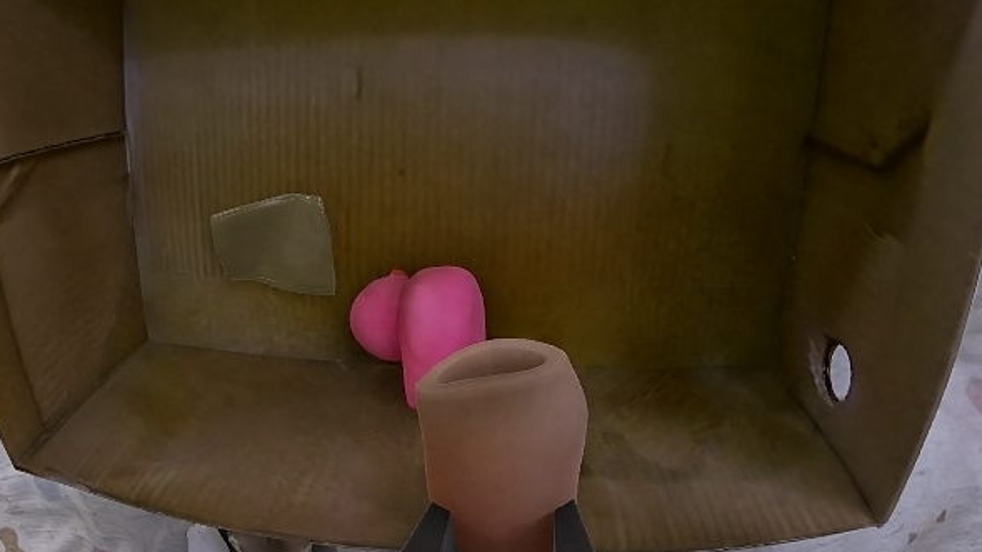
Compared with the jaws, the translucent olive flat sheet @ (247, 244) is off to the left.
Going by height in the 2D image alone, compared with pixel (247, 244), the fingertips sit lower.
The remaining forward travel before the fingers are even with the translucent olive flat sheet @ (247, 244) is 10 centimetres.
